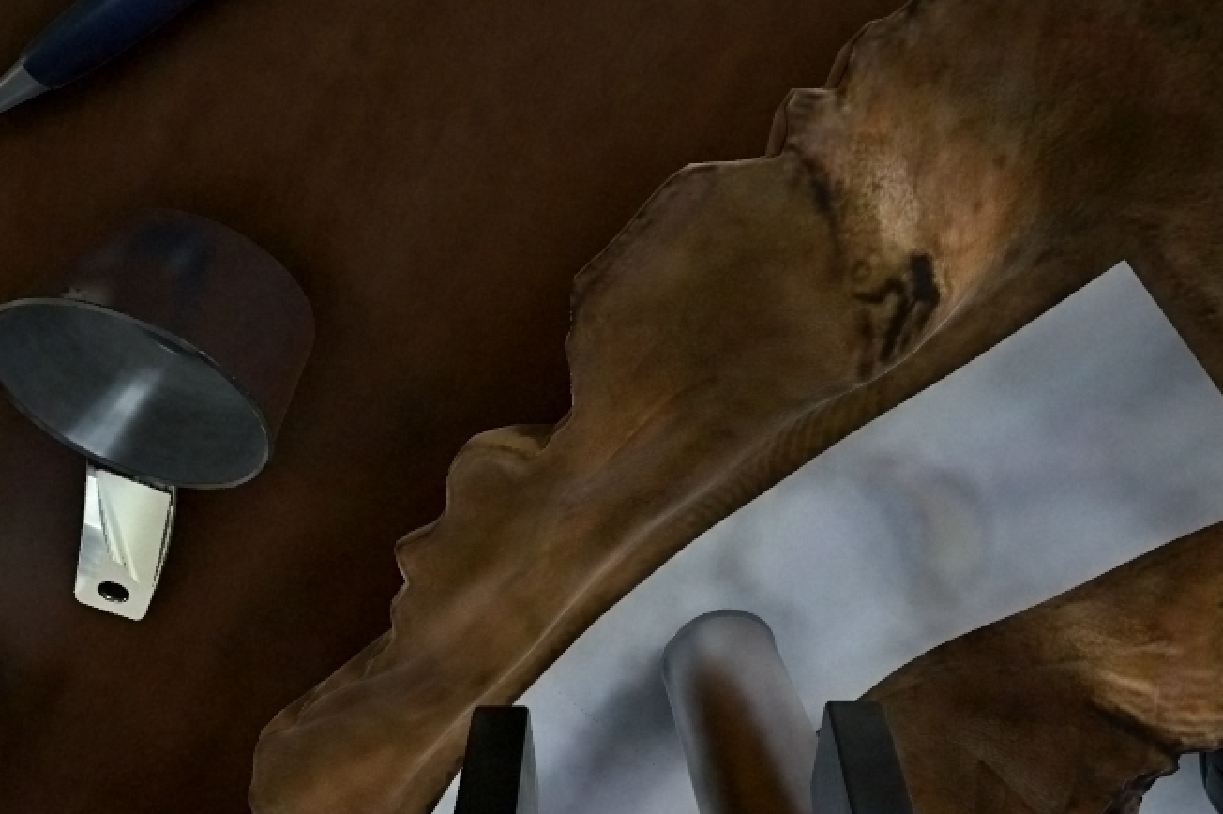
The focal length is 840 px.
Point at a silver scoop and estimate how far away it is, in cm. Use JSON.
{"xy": [141, 372], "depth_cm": 18.4}
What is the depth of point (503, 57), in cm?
17.3
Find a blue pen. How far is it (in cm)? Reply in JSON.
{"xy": [130, 21], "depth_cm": 15.4}
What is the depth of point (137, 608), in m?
0.218
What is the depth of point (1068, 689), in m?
0.227
